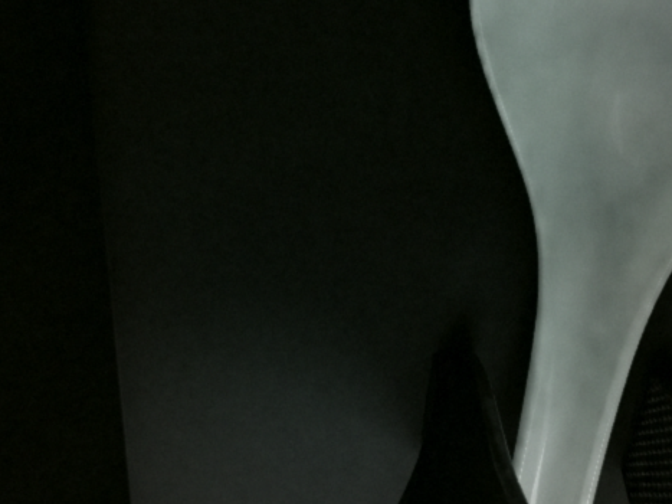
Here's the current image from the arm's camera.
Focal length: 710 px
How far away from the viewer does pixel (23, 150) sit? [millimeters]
98

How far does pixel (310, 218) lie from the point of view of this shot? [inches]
4.4

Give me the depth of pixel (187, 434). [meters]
0.125

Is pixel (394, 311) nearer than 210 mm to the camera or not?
yes

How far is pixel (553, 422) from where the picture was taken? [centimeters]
11.4

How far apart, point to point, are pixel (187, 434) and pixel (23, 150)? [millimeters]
56

